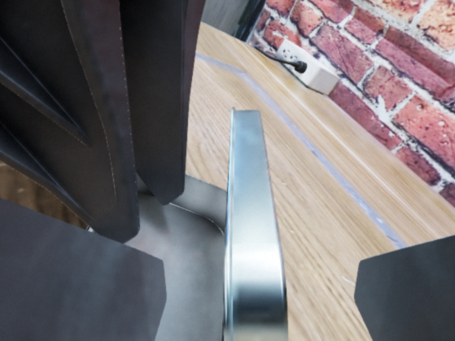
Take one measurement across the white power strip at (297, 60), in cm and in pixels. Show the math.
Real span ~ 6.0 cm
Opposite edges: (289, 72), (306, 51)
Span in the image = sqrt((306 - 289)**2 + (72 - 51)**2) = 27 px
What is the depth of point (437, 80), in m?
0.519
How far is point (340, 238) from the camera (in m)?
0.219
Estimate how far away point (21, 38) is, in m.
0.079
